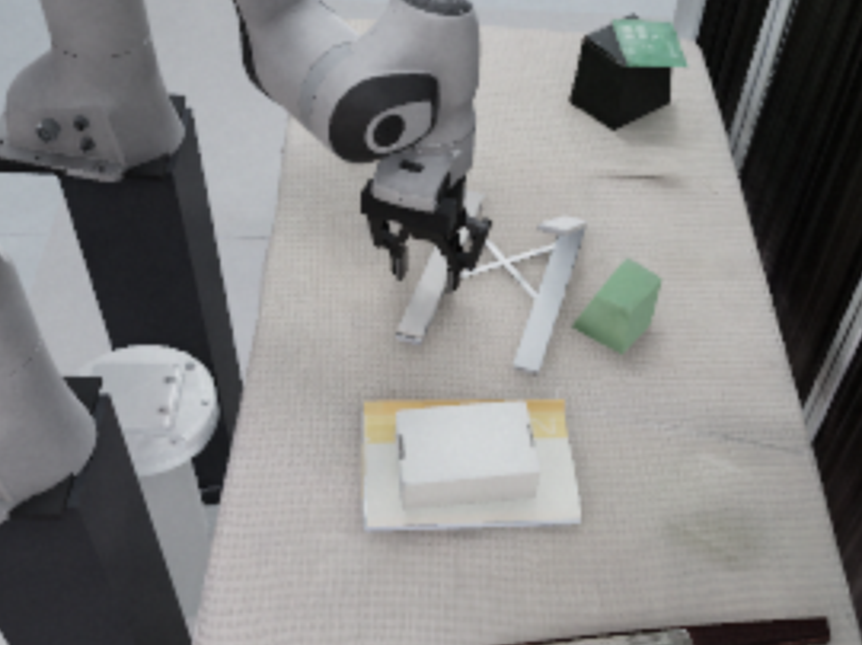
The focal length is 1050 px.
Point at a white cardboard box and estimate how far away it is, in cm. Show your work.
Location: (458, 470)
Endpoints: (396, 460), (535, 448)
Apparent size = sqrt((535 - 396)^2 + (460 - 448)^2) = 140 px
Actual size ≈ 13.3 cm
Distance from the camera = focal length * actual size / apparent size = 1050 * 13.3 / 140 = 99.8 cm
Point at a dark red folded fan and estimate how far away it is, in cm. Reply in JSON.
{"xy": [732, 643], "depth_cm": 93.3}
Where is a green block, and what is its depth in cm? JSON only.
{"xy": [630, 314], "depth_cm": 111.7}
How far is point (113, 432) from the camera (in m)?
1.082
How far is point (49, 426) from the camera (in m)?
0.952
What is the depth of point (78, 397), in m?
1.049
